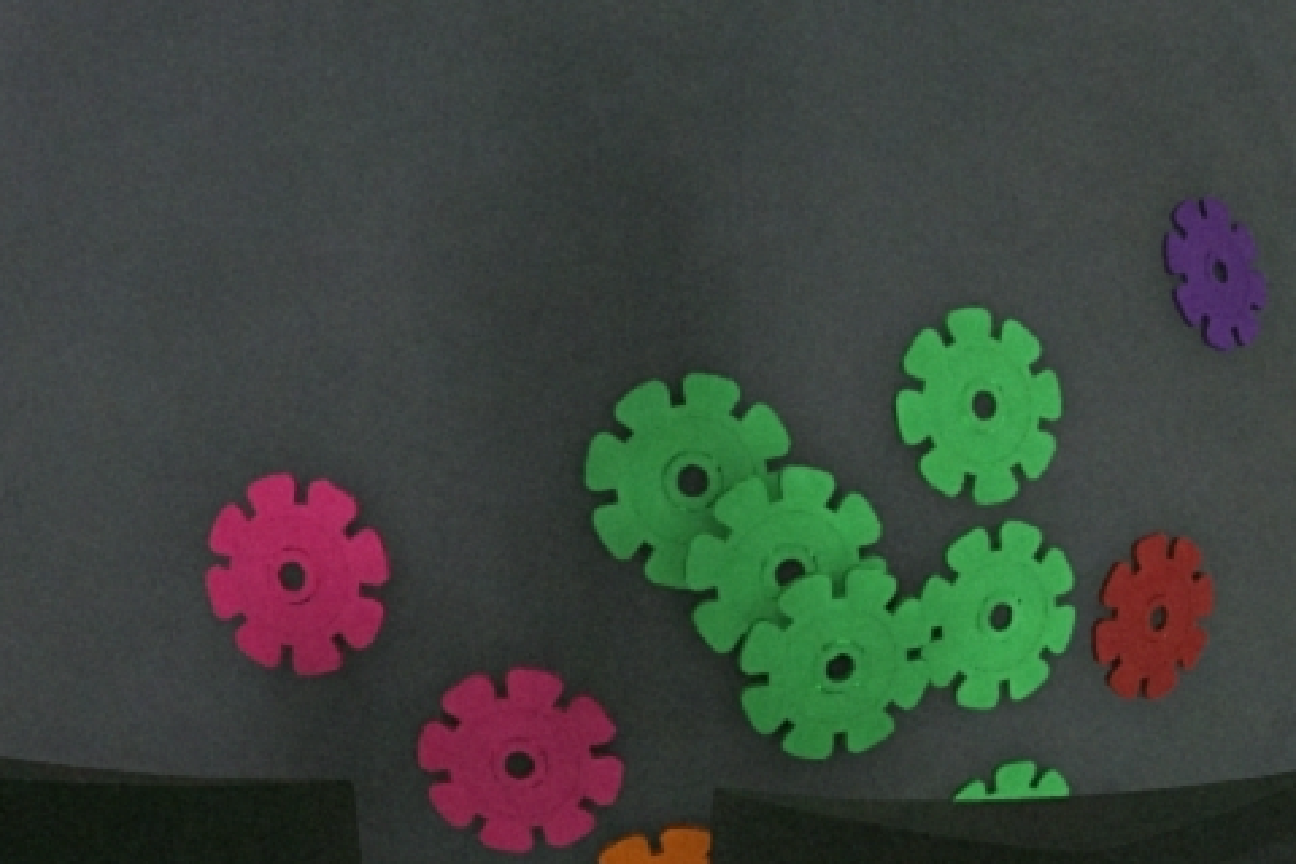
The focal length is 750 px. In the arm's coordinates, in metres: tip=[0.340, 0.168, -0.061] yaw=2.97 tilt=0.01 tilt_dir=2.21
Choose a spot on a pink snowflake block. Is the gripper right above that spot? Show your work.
Pink snowflake block: at (514, 730)
Spot straight below the gripper: (542, 772)
Gap right in the picture ≈ -0.004 m
Gap up in the picture ≈ 0.006 m
Picture right, in the arm's axes = (cos(yaw), sin(yaw)) = (cos(2.97), sin(2.97)) = (-0.985, 0.171)
Picture up, in the arm's axes = (-sin(yaw), cos(yaw)) = (-0.171, -0.985)
Move = gap right × picture right + gap up × picture up = -0.004 × (-0.985, 0.171) + 0.006 × (-0.171, -0.985) = (0.003, -0.007) m
Goal = tip + move = (0.340, 0.168) + (0.003, -0.007) = (0.343, 0.161) m
Distance to move = √(0.003² + (-0.007)²) = 0.008 m
Lined up (within 0.02 m)? 0.008 < 0.02, so yes
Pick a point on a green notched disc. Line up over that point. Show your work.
Green notched disc: at (1035, 395)
Spot straight below the gripper: (542, 772)
Gap right in the picture ≈ 0.083 m
Gap up in the picture ≈ 0.060 m
Picture right, in the arm's axes = (cos(yaw), sin(yaw)) = (cos(2.97), sin(2.97)) = (-0.985, 0.171)
Picture up, in the arm's axes = (-sin(yaw), cos(yaw)) = (-0.171, -0.985)
Move = gap right × picture right + gap up × picture up = 0.083 × (-0.985, 0.171) + 0.060 × (-0.171, -0.985) = (-0.092, -0.045) m
Goal = tip + move = (0.340, 0.168) + (-0.092, -0.045) = (0.248, 0.123) m
Distance to move = √((-0.092)² + (-0.045)²) = 0.102 m
Already lined up (within 0.02 m)? 0.102 ≥ 0.02, so no
